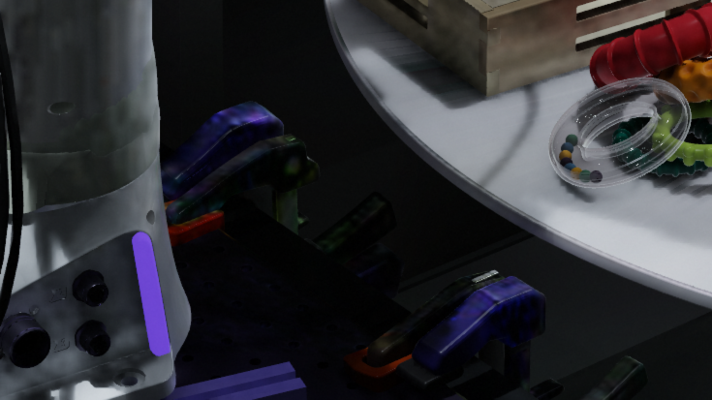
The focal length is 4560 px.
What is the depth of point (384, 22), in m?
2.72
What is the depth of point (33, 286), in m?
2.27
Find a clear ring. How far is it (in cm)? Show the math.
Position in the image: (610, 109)
Edge pixels: (553, 165), (685, 99)
Size in the image = √((685 − 553)² + (165 − 99)²) = 148 px
Real size ≈ 8.3 cm
Depth = focal length × real size ÷ size in the image = 4560 × 8.3 ÷ 148 = 255.7 cm
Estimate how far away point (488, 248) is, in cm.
445.6
